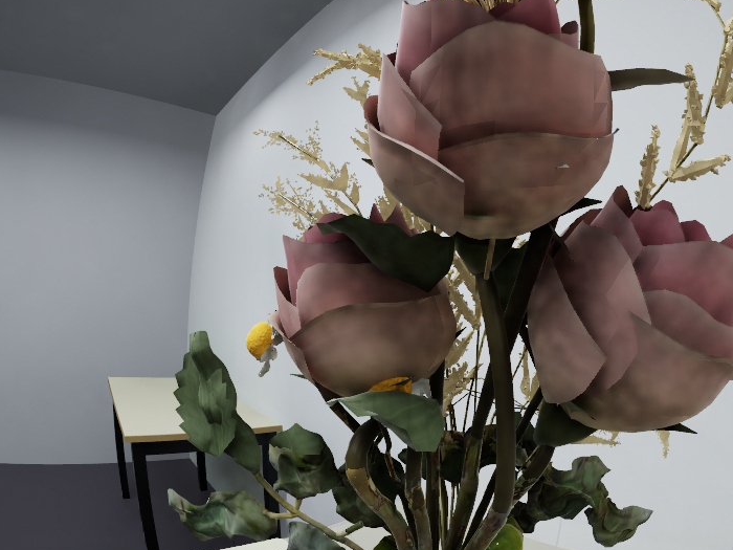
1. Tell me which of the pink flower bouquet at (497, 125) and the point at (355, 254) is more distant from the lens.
The point at (355, 254)
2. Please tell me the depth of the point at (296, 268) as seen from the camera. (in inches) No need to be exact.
Roughly 3in
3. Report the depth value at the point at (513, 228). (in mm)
Roughly 53mm
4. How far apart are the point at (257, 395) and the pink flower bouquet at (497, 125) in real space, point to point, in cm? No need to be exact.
Roughly 200cm
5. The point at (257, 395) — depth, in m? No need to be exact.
Roughly 1.87m
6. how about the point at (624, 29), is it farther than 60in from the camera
Nope
